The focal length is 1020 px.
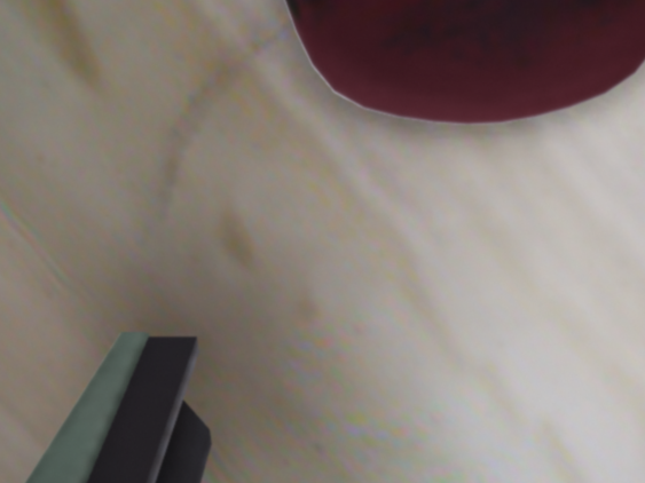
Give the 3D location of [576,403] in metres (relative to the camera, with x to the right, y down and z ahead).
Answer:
(0.050, 0.032, 0.197)

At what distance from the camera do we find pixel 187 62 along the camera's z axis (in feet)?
0.689

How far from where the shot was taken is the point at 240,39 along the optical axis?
0.682 ft

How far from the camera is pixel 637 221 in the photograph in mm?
194

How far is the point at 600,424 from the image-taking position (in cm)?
19.6

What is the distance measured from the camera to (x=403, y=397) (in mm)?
203

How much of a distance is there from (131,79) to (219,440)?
7.5cm

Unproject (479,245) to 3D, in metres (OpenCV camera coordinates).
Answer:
(0.031, 0.001, 0.200)

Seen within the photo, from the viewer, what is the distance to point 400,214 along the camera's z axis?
7.98 inches

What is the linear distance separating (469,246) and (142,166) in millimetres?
68

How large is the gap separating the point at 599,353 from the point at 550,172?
3.7 centimetres

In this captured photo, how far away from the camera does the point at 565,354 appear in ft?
0.648

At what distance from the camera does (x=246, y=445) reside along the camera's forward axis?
20.9 cm

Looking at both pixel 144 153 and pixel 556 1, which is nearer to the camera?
pixel 556 1

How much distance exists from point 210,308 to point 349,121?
1.86 inches

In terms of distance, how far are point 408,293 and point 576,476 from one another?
0.163 ft

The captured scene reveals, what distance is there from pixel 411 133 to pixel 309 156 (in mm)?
21

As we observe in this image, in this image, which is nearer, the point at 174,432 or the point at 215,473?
the point at 174,432

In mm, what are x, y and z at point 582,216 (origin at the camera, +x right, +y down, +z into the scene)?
(51, -5, 196)

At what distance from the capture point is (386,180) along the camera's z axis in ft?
0.666
